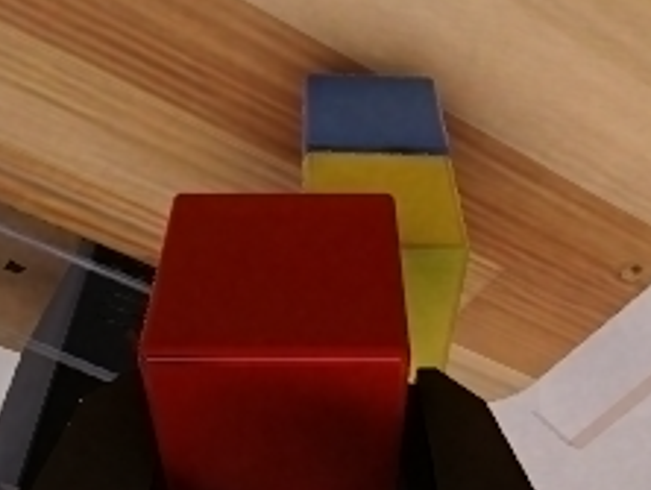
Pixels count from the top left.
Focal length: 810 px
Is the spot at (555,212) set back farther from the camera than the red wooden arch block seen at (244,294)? yes
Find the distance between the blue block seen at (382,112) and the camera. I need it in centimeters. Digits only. 16.3
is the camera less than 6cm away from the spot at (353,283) no
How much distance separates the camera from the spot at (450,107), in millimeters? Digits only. 182
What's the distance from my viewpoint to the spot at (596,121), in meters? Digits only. 0.184
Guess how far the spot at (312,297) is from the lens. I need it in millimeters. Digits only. 92
